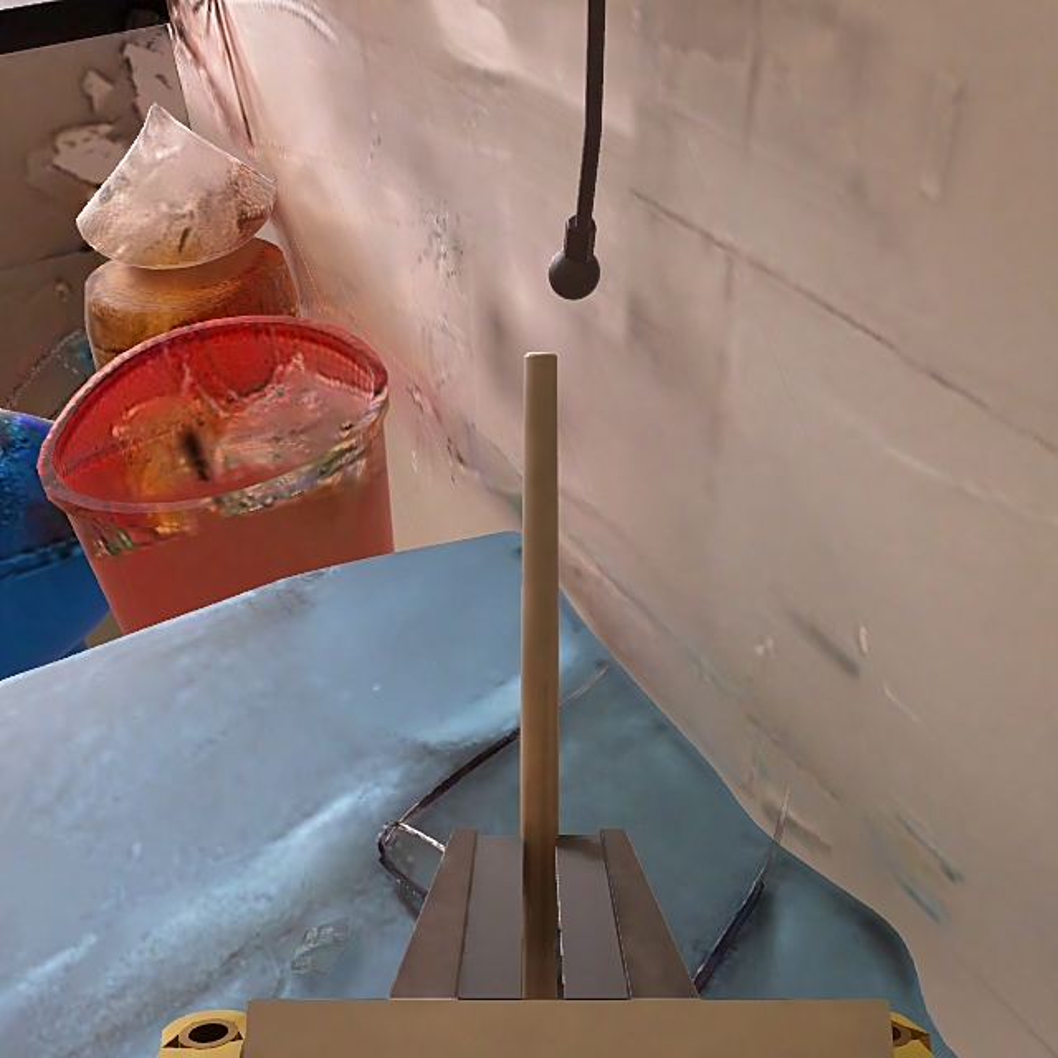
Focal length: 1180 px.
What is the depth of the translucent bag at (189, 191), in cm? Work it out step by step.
Real span ≈ 13.8 cm
Edge pixels: (140, 267), (219, 148)
Span in the image = √((219 − 140)² + (267 − 148)²) = 143 px
Distance from the camera = focal length × real span ÷ span in the image = 1180 × 13.8 ÷ 143 = 113.9 cm
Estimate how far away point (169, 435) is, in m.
1.005
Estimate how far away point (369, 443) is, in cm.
89.5
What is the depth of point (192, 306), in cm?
111.2
